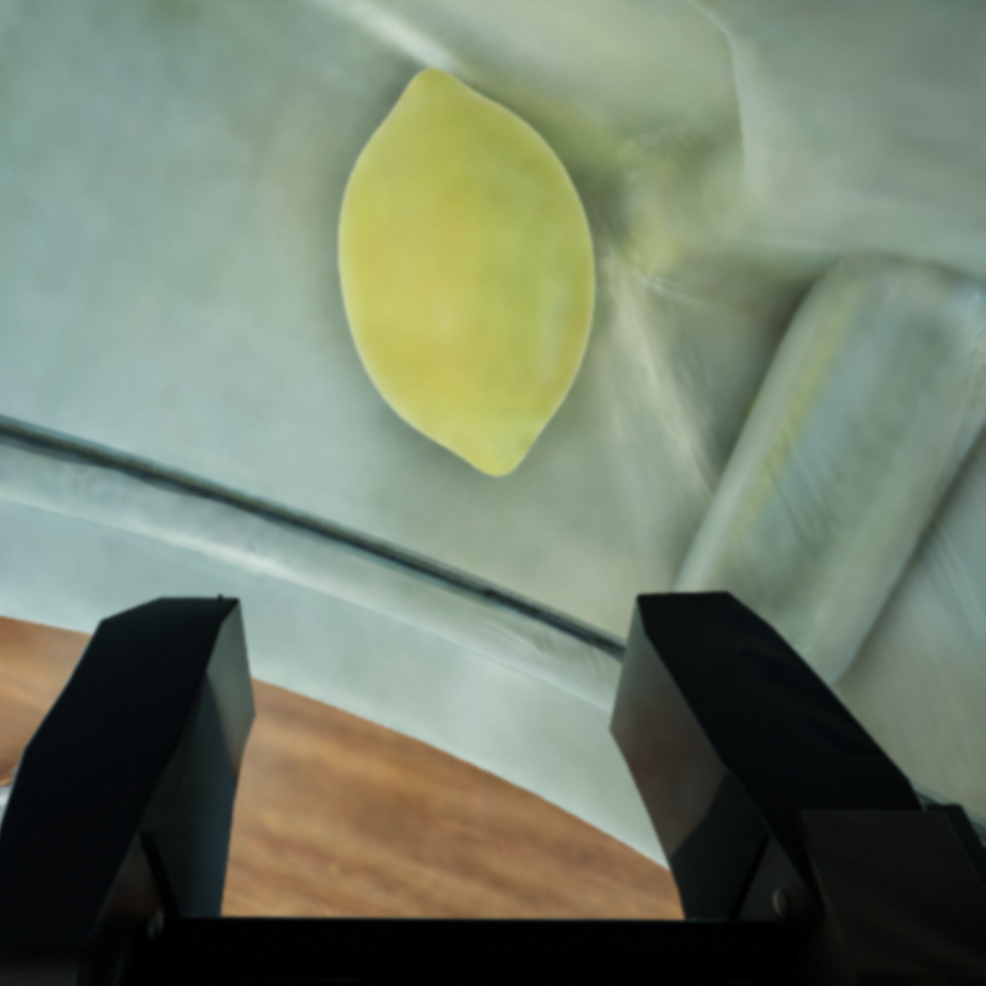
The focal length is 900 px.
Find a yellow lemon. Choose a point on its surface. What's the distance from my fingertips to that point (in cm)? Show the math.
Where the fingertips would meet: pixel (431, 642), depth: about 11.7 cm
Yellow lemon: pixel (480, 295), depth: about 12.6 cm
Forward = object depth - fingertip depth = 12.6 - 11.7 = 0.9 cm
Right of the fingertips: about 0.7 cm
Down from the fingertips: about -4.8 cm
Total distance = sqrt(forward^2 + right^2 + down^2) = sqrt(0.9^2 + 0.7^2 + (-4.8)^2) = 4.9 cm
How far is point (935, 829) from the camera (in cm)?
8.0
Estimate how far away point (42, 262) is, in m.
0.142
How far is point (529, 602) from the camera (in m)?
0.176
